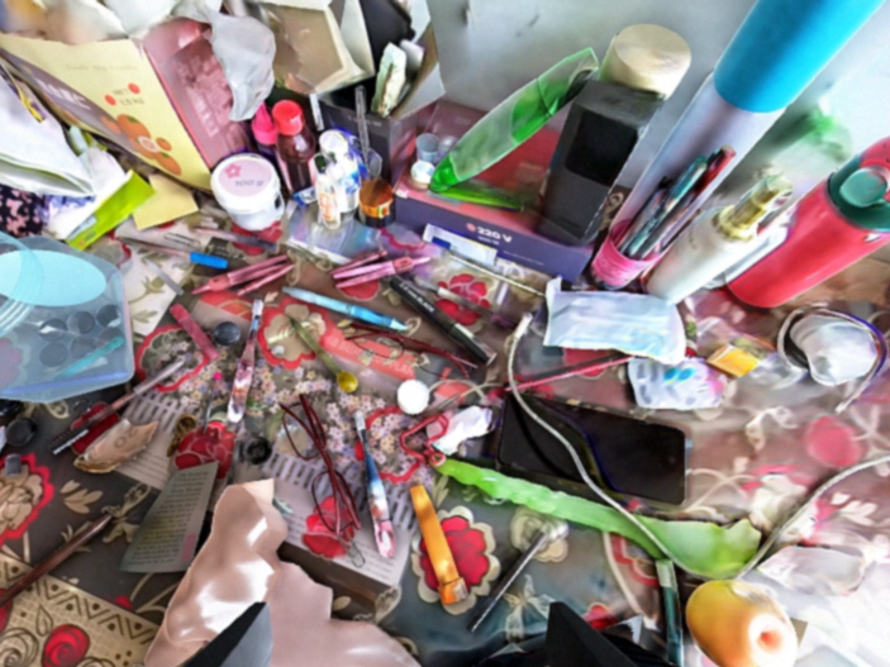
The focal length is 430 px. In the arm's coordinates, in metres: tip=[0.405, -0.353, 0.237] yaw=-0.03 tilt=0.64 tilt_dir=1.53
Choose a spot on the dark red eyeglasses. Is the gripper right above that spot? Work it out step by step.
Dark red eyeglasses: at (295, 422)
Spot straight below the gripper: (404, 551)
Gap right in the image ~ -0.104 m
Gap up in the image ~ 0.114 m
Image right, in the arm's axes = (cos(yaw), sin(yaw)) = (cos(-0.03), sin(-0.03)) = (1.000, -0.030)
Image up, in the arm's axes = (-sin(yaw), cos(yaw)) = (0.030, 1.000)
Move = gap right * image right + gap up * image up = -0.104 * (1.000, -0.030) + 0.114 * (0.030, 1.000) = (-0.101, 0.117) m
New position = tip + move = (0.405, -0.353) + (-0.101, 0.117) = (0.304, -0.236) m
Distance to move = sqrt((-0.101)**2 + 0.117**2) = 0.155 m
Lined up (within 0.02 m)? 0.155 >= 0.02, so no
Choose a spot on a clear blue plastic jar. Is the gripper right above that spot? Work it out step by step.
Clear blue plastic jar: at (12, 300)
Spot straight below the gripper: (404, 551)
Gap right in the image ~ -0.281 m
Gap up in the image ~ 0.172 m
Image right, in the arm's axes = (cos(yaw), sin(yaw)) = (cos(-0.03), sin(-0.03)) = (1.000, -0.030)
Image up, in the arm's axes = (-sin(yaw), cos(yaw)) = (0.030, 1.000)
Move = gap right * image right + gap up * image up = -0.281 * (1.000, -0.030) + 0.172 * (0.030, 1.000) = (-0.276, 0.180) m
New position = tip + move = (0.405, -0.353) + (-0.276, 0.180) = (0.129, -0.173) m
Distance to move = sqrt((-0.276)**2 + 0.180**2) = 0.330 m
Lined up (within 0.02 m)? 0.330 >= 0.02, so no
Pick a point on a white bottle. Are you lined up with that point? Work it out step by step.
White bottle: at (703, 248)
Spot straight below the gripper: (404, 551)
Gap right in the image ~ 0.262 m
Gap up in the image ~ 0.251 m
Image right, in the arm's axes = (cos(yaw), sin(yaw)) = (cos(-0.03), sin(-0.03)) = (1.000, -0.030)
Image up, in the arm's axes = (-sin(yaw), cos(yaw)) = (0.030, 1.000)
Move = gap right * image right + gap up * image up = 0.262 * (1.000, -0.030) + 0.251 * (0.030, 1.000) = (0.270, 0.243) m
New position = tip + move = (0.405, -0.353) + (0.270, 0.243) = (0.675, -0.110) m
Distance to move = sqrt(0.270**2 + 0.243**2) = 0.363 m
Lined up (within 0.02 m)? 0.363 >= 0.02, so no
